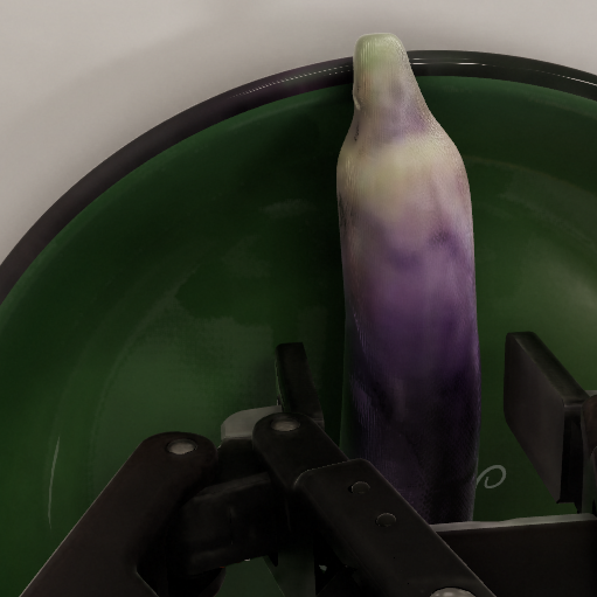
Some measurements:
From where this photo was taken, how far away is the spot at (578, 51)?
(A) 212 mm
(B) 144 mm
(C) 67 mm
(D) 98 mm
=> (A)
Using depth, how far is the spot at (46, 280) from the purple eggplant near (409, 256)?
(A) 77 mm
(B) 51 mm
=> (A)
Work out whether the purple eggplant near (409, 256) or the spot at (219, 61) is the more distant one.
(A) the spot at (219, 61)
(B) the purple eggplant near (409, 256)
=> (A)
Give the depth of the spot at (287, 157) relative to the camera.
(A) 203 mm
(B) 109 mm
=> (A)
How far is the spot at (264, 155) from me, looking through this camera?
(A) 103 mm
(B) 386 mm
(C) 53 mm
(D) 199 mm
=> (D)
